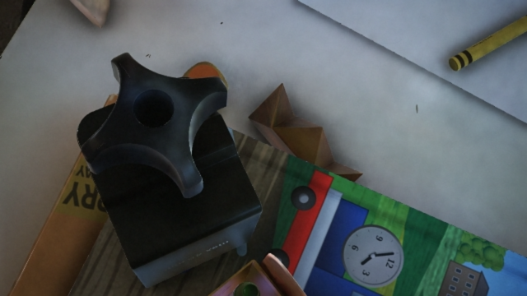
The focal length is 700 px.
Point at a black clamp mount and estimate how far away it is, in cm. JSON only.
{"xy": [161, 157], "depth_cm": 18.9}
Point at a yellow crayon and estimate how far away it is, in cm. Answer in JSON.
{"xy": [488, 43], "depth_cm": 39.5}
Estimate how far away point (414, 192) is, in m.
0.377
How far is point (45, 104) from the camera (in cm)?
37.3
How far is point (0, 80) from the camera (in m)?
0.375
